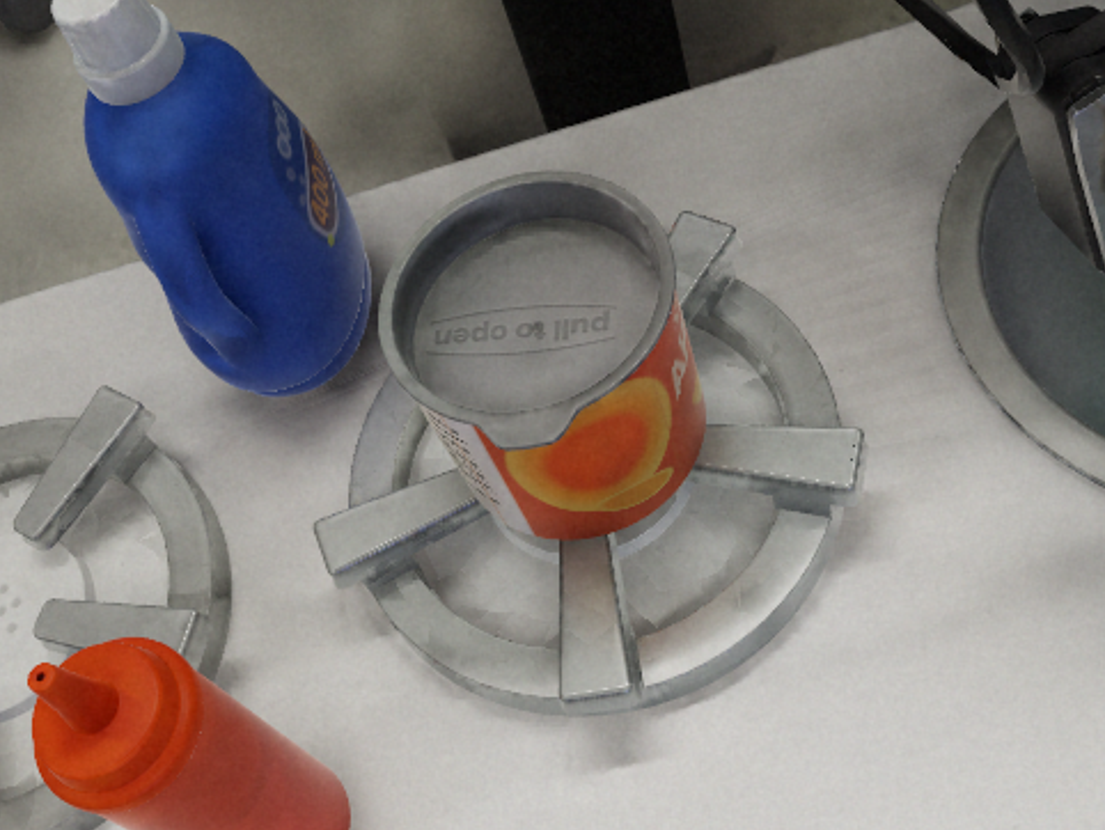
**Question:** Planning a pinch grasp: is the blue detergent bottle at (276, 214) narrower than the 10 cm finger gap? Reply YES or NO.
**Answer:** YES

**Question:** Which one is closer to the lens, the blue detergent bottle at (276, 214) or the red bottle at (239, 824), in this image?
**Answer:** The red bottle

